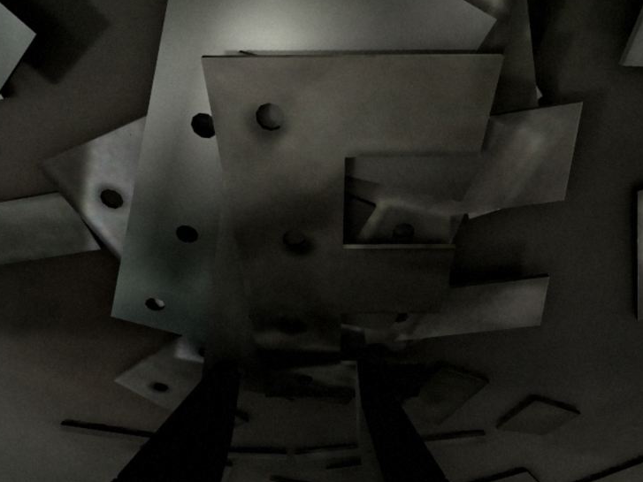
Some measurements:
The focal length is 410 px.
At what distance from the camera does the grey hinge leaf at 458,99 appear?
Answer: 70 mm
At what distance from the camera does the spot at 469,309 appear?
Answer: 110 mm
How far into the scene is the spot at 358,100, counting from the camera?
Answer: 70 mm
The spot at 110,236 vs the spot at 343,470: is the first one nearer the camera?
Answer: yes
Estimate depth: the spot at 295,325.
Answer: 108 mm
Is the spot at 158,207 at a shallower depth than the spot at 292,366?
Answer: yes
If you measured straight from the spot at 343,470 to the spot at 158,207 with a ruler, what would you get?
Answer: 150 mm
